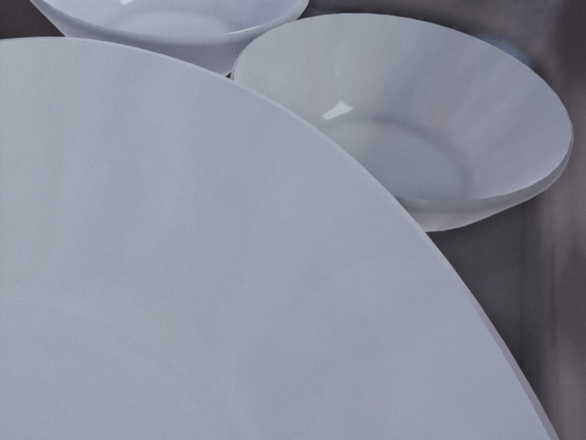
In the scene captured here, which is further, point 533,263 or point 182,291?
point 533,263

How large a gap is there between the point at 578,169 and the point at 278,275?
0.072 metres

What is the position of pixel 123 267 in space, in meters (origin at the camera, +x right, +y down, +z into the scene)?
(-0.029, 0.008, 0.119)

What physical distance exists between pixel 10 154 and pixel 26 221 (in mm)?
12

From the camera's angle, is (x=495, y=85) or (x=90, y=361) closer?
(x=90, y=361)

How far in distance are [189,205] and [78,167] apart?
0.022m

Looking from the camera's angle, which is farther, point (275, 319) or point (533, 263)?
point (533, 263)

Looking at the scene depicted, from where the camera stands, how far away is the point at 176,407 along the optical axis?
107 millimetres

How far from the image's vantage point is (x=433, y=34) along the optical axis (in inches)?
6.64

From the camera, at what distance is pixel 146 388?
108 millimetres

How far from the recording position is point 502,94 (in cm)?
16.0

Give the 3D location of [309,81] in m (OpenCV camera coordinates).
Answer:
(0.004, -0.033, 0.165)

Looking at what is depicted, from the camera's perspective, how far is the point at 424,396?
8.8 centimetres

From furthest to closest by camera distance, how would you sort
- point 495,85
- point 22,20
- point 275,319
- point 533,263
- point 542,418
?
point 22,20 > point 495,85 > point 533,263 > point 275,319 > point 542,418

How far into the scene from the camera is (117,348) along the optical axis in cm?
11.3

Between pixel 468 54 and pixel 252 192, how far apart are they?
7.8 centimetres

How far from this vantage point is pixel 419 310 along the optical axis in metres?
0.093

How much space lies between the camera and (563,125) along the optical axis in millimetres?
143

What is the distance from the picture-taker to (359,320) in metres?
0.099

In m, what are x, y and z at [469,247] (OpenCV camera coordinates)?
(0.037, 0.006, 0.146)

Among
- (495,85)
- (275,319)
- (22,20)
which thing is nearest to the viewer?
(275,319)

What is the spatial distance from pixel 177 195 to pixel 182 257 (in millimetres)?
11

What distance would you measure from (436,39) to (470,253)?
5.6 cm
